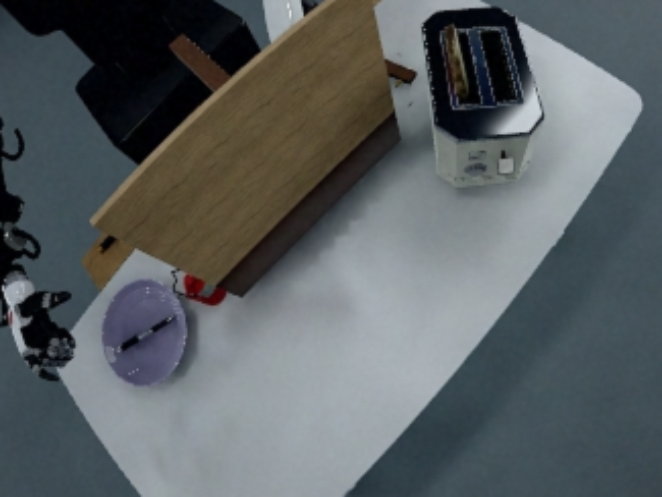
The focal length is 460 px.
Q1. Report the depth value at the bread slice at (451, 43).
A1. ~0.569 m

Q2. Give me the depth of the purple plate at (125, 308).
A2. ~0.825 m

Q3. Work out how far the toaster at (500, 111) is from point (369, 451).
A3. ~0.539 m

